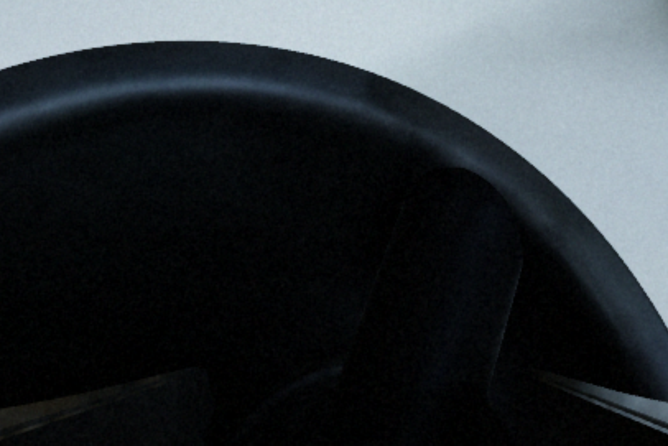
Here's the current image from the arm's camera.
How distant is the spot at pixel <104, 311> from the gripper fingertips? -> 74 mm
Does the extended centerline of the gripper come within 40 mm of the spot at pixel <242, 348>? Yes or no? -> No
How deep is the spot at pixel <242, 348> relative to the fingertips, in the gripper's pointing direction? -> 70 mm
